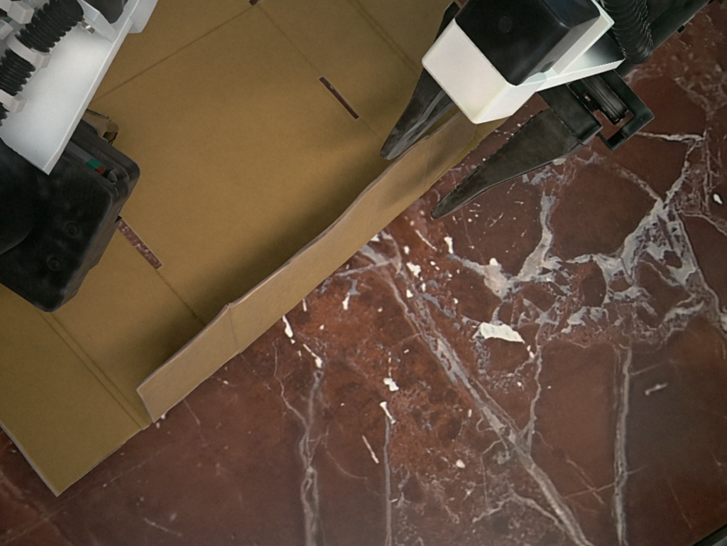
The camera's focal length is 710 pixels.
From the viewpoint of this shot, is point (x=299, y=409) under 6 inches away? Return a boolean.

False

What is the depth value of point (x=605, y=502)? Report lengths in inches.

I'd say 15.4 inches.

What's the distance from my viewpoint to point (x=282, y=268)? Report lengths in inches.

12.8 inches, roughly.

